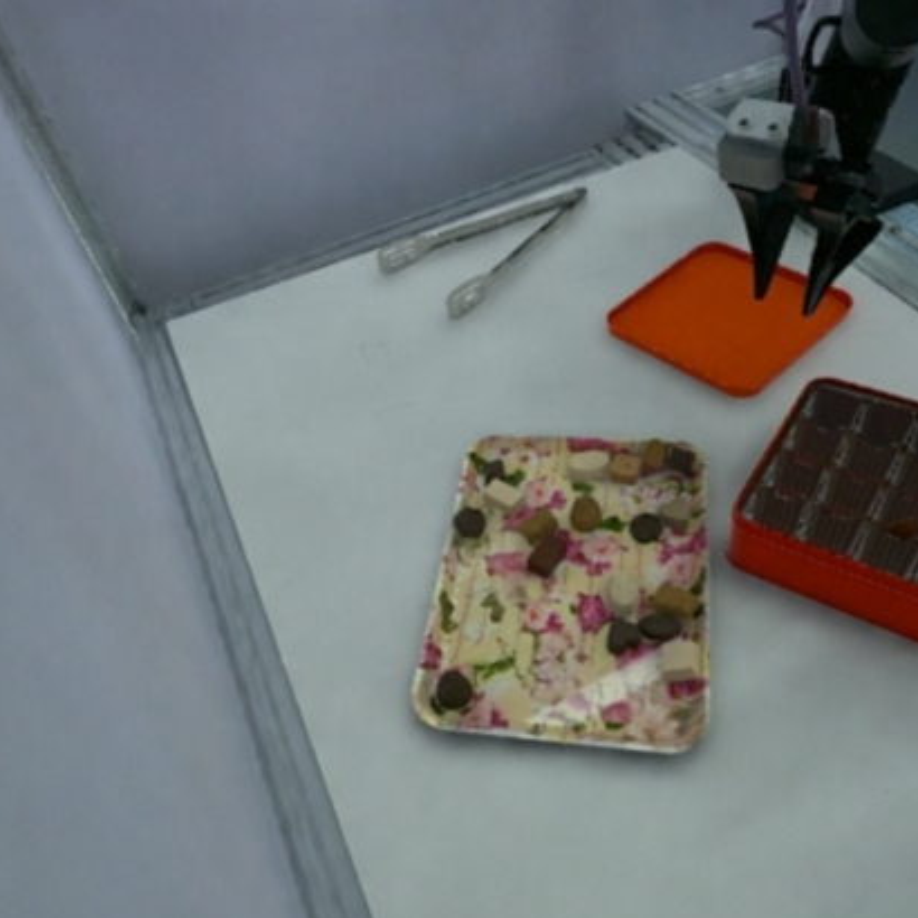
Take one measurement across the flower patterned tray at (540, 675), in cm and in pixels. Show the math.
Physical size ≈ 21.7 cm
Edge pixels: (434, 589), (709, 597)
Apparent size = sqrt((709 - 434)^2 + (597 - 589)^2) = 275 px
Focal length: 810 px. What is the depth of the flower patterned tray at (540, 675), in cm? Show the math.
Depth = focal length * physical size / apparent size = 810 * 21.7 / 275 = 63.9 cm
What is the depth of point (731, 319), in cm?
85.0
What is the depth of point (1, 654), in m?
0.276
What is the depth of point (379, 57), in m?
0.987
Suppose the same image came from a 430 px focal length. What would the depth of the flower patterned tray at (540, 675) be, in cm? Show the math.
Depth = focal length * physical size / apparent size = 430 * 21.7 / 275 = 33.9 cm
